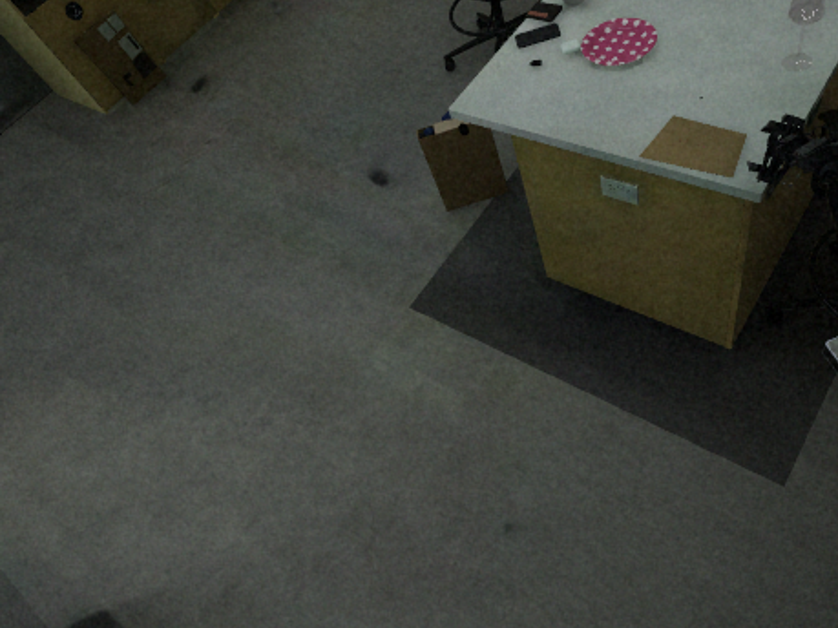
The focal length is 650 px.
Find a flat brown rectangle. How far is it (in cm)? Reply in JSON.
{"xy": [678, 137], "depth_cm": 171.3}
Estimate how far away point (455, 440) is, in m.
2.413
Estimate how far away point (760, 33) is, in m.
1.858
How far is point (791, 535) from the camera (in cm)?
196.5
